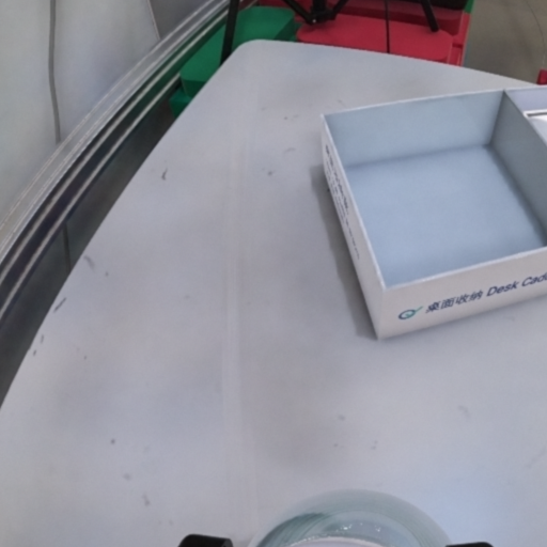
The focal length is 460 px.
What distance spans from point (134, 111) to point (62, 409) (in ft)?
1.55

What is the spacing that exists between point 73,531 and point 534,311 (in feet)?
1.44

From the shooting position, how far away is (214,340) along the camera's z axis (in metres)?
0.39

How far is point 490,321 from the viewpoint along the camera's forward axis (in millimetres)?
356

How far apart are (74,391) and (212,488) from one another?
6.17 inches

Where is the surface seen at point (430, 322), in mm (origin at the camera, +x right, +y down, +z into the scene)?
(126, 40, 356)

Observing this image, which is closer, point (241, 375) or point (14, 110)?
point (241, 375)

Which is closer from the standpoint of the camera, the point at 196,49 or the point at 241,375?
the point at 241,375

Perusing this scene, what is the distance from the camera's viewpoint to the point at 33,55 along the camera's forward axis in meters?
0.53

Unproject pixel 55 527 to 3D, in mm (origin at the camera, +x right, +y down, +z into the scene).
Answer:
(-193, 208, 321)

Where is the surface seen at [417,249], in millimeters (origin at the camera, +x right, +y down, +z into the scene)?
(130, -22, 402)

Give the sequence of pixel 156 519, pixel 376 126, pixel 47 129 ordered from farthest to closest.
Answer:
pixel 47 129 > pixel 376 126 > pixel 156 519

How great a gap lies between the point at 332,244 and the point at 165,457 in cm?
24.0

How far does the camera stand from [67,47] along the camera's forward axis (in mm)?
582

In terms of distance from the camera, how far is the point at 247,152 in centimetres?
50.9

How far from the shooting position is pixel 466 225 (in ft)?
1.34

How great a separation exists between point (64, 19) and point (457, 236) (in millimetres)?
605

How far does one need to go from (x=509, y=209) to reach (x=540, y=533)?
304 millimetres

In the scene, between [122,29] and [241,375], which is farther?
[122,29]

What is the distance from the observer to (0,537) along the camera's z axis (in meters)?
0.32

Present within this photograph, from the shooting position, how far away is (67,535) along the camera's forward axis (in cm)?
31.6

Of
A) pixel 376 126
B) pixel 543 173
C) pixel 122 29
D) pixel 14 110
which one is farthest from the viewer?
pixel 122 29

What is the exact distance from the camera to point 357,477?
31.1cm
